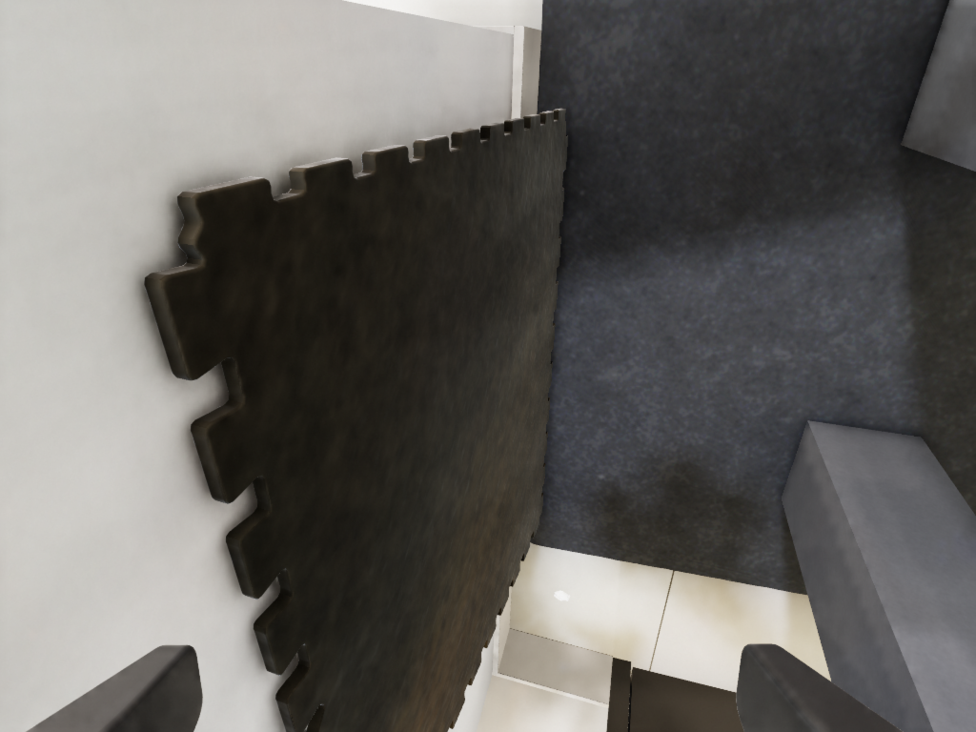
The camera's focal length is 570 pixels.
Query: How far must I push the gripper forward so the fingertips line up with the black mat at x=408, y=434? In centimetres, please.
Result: About 30.0 centimetres along the axis.
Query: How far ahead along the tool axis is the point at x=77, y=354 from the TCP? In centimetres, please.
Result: Approx. 9.8 centimetres.
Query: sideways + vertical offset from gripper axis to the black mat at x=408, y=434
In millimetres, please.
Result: Go 51 millimetres to the left and 81 millimetres down.
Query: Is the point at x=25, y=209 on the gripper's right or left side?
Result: Pretty sure it's left.
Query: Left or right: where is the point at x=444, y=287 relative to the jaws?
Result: Left.
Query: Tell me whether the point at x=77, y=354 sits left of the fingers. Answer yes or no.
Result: Yes.
